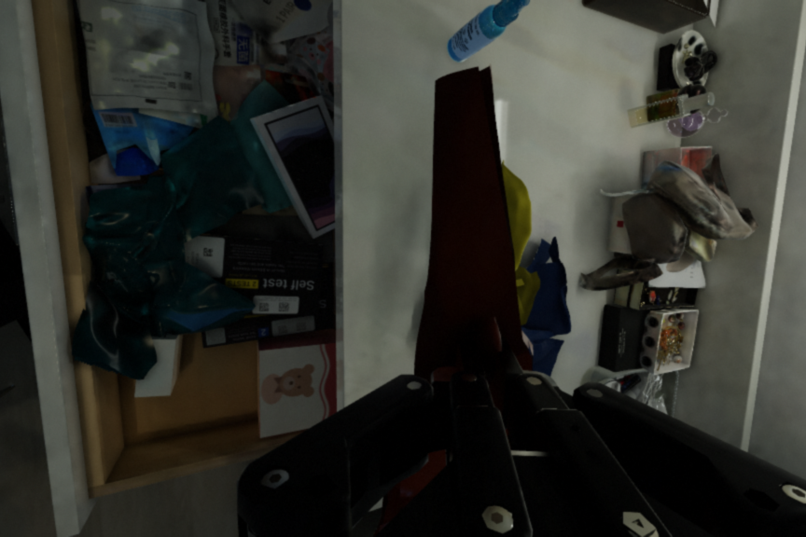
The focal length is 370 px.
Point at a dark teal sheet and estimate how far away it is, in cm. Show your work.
Location: (131, 239)
Edge pixels: (118, 188), (206, 330)
Span in the image = √((206 − 118)² + (330 − 188)²) = 167 px
Real span ≈ 19.9 cm
Distance = focal length × real span / span in the image = 370 × 19.9 / 167 = 44.1 cm
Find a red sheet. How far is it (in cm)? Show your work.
Location: (467, 285)
Edge pixels: (473, 67), (473, 339)
Span in the image = 339 − 67 = 272 px
Real span ≈ 10.1 cm
Distance = focal length × real span / span in the image = 370 × 10.1 / 272 = 13.7 cm
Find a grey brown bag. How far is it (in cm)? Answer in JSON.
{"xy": [718, 216], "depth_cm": 48.3}
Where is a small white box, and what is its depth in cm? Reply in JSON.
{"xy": [169, 372], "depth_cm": 47.0}
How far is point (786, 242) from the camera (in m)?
0.581
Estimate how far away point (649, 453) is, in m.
0.103
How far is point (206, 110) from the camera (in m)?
0.477
